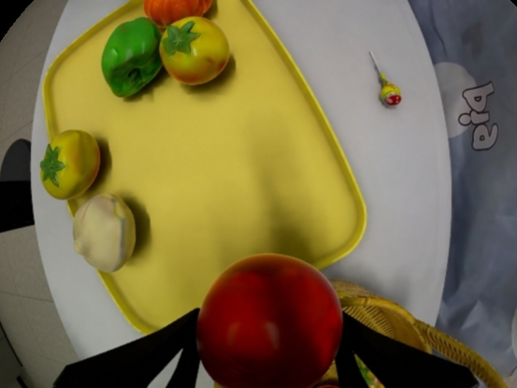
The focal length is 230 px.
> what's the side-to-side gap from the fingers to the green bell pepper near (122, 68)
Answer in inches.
5.3 left
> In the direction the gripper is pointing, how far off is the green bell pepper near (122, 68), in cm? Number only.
9.2
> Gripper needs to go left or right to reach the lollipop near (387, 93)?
right
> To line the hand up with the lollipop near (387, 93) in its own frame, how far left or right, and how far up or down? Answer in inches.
5.3 right, 6.2 up
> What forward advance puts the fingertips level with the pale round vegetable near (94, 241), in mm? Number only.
51
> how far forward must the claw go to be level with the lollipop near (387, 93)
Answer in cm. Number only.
15.0
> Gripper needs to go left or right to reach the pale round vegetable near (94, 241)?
left
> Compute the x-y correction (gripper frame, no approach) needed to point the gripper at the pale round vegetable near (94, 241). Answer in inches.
5.8 left, 0.8 up
